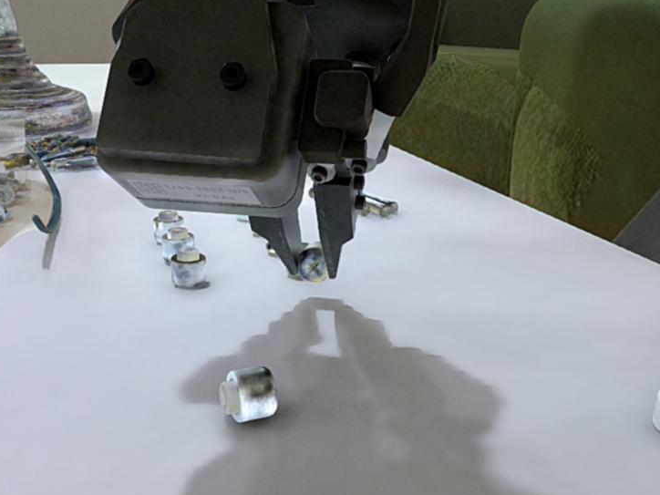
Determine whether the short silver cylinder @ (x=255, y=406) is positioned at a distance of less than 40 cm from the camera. yes
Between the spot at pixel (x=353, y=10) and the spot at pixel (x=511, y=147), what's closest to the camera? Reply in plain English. Between the spot at pixel (x=353, y=10) and the spot at pixel (x=511, y=147), the lens is nearest to the spot at pixel (x=353, y=10).
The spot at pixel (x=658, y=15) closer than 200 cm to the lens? yes
